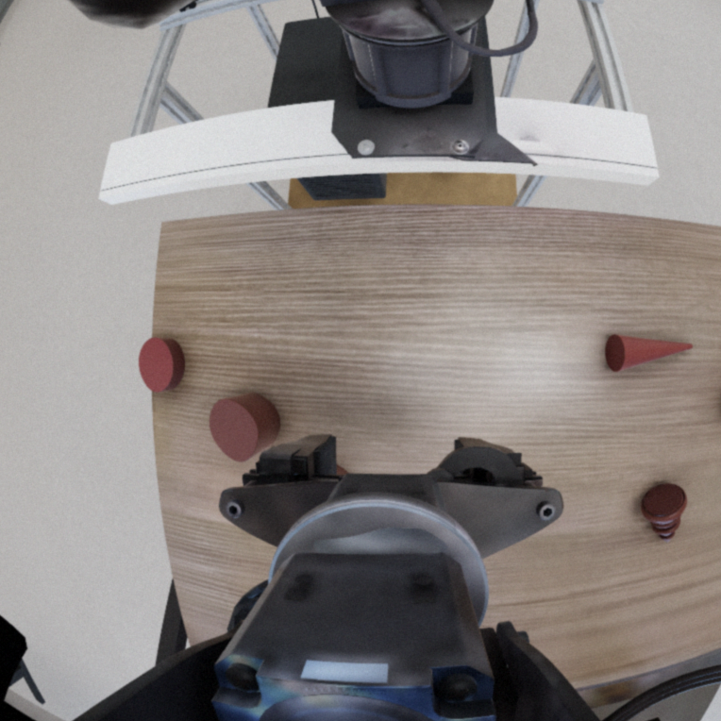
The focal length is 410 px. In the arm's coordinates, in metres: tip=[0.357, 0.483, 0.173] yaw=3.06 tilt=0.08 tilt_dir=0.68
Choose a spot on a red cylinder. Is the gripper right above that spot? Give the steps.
Red cylinder: at (260, 419)
Where the gripper would land: (406, 423)
Offset right in the image ≈ -0.089 m
Offset up in the image ≈ 0.005 m
Image right, in the arm's axes = (cos(yaw), sin(yaw)) = (cos(3.06), sin(3.06)) = (-0.997, 0.082)
Image up, in the arm's axes = (-sin(yaw), cos(yaw)) = (-0.082, -0.997)
Move = offset right × image right + offset up × image up = -0.089 × (-0.997, 0.082) + 0.005 × (-0.082, -0.997) = (0.088, -0.012) m
New position = tip + move = (0.357, 0.483) + (0.088, -0.012) = (0.445, 0.471) m
Distance to move = √(0.088² + (-0.012)²) = 0.089 m
Lined up (within 0.02 m)? 0.089 ≥ 0.02, so no
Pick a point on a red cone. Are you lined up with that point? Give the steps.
Red cone: at (637, 349)
Where the gripper would land: (406, 423)
Offset right in the image ≈ 0.152 m
Offset up in the image ≈ 0.049 m
Image right, in the arm's axes = (cos(yaw), sin(yaw)) = (cos(3.06), sin(3.06)) = (-0.997, 0.082)
Image up, in the arm's axes = (-sin(yaw), cos(yaw)) = (-0.082, -0.997)
Move = offset right × image right + offset up × image up = 0.152 × (-0.997, 0.082) + 0.049 × (-0.082, -0.997) = (-0.156, -0.036) m
New position = tip + move = (0.357, 0.483) + (-0.156, -0.036) = (0.201, 0.447) m
Distance to move = √((-0.156)² + (-0.036)²) = 0.160 m
Lined up (within 0.02 m)? 0.160 ≥ 0.02, so no
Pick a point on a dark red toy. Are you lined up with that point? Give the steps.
Dark red toy: at (660, 501)
Where the gripper would land: (406, 423)
Offset right in the image ≈ 0.181 m
Offset up in the image ≈ -0.060 m
Image right, in the arm's axes = (cos(yaw), sin(yaw)) = (cos(3.06), sin(3.06)) = (-0.997, 0.082)
Image up, in the arm's axes = (-sin(yaw), cos(yaw)) = (-0.082, -0.997)
Move = offset right × image right + offset up × image up = 0.181 × (-0.997, 0.082) + (-0.060) × (-0.082, -0.997) = (-0.176, 0.075) m
New position = tip + move = (0.357, 0.483) + (-0.176, 0.075) = (0.181, 0.558) m
Distance to move = √((-0.176)² + 0.075²) = 0.191 m
Lined up (within 0.02 m)? 0.191 ≥ 0.02, so no
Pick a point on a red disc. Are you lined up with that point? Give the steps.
Red disc: at (156, 367)
Where the gripper would land: (406, 423)
Offset right in the image ≈ -0.182 m
Offset up in the image ≈ 0.032 m
Image right, in the arm's axes = (cos(yaw), sin(yaw)) = (cos(3.06), sin(3.06)) = (-0.997, 0.082)
Image up, in the arm's axes = (-sin(yaw), cos(yaw)) = (-0.082, -0.997)
Move = offset right × image right + offset up × image up = -0.182 × (-0.997, 0.082) + 0.032 × (-0.082, -0.997) = (0.179, -0.047) m
New position = tip + move = (0.357, 0.483) + (0.179, -0.047) = (0.536, 0.436) m
Distance to move = √(0.179² + (-0.047)²) = 0.185 m
Lined up (within 0.02 m)? 0.185 ≥ 0.02, so no
